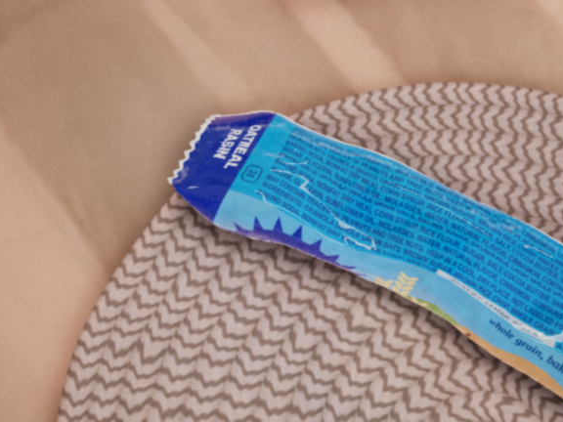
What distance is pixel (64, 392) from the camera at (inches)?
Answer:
9.0
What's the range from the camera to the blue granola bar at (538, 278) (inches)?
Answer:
8.9
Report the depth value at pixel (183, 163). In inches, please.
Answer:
9.2
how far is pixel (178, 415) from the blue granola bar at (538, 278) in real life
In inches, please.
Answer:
3.5
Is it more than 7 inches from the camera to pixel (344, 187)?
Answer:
Yes
